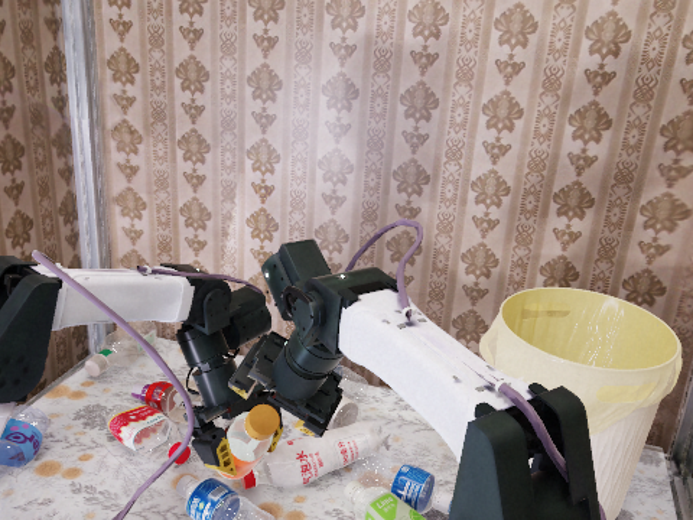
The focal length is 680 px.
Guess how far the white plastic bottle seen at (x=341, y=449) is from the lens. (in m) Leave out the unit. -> 1.09
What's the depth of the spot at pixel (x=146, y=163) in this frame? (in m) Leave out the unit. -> 1.35
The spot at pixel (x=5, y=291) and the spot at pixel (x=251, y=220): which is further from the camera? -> spot at pixel (x=251, y=220)
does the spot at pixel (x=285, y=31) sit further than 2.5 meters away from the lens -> no
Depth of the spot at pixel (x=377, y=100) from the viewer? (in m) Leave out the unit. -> 1.17
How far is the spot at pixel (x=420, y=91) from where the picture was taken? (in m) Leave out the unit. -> 1.15
